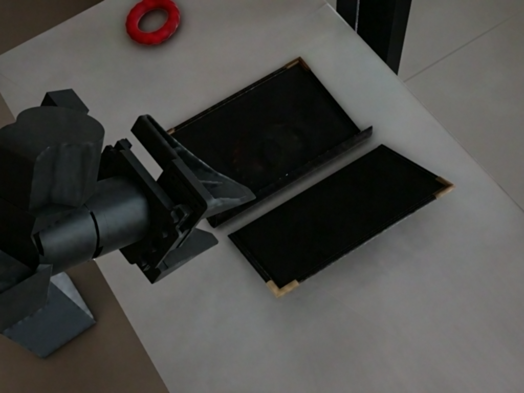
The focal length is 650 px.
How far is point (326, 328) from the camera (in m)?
0.71
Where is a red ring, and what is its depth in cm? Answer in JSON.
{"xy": [143, 4], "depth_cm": 91.8}
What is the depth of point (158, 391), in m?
1.43
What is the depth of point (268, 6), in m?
0.92
